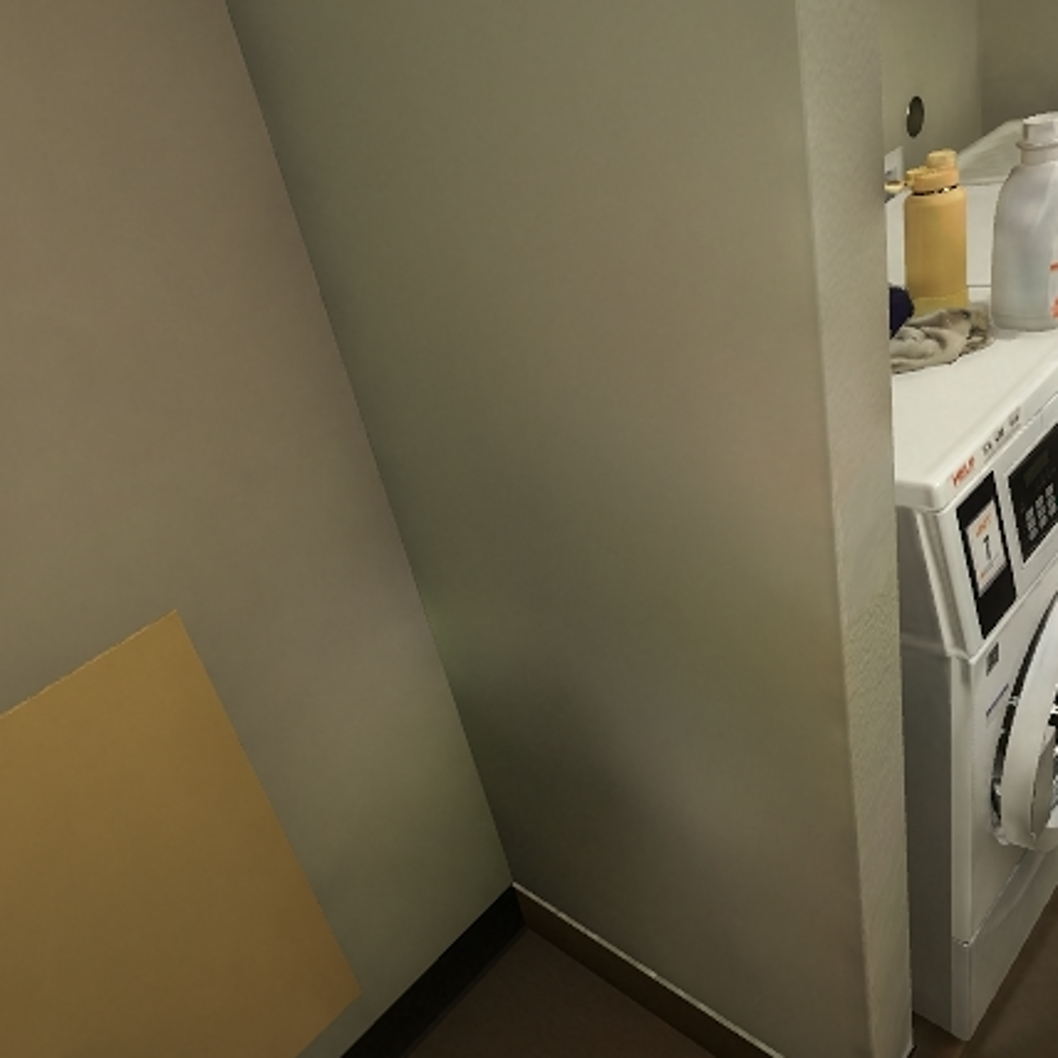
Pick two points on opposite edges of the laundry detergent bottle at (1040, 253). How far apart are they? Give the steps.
Physical size ≈ 26.9 cm
Opposite edges: (1037, 331), (1045, 141)
Size in the image = √((1045 − 1037)² + (331 − 141)²) = 190 px
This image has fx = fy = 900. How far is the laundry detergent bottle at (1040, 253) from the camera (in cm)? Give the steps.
Depth = focal length × physical size / size in the image = 900 × 26.9 / 190 = 127.4 cm
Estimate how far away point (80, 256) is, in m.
1.126
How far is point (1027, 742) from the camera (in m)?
1.275
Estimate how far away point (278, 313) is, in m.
1.322
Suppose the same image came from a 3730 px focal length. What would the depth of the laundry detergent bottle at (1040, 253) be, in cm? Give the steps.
Depth = focal length × physical size / size in the image = 3730 × 26.9 / 190 = 528.1 cm
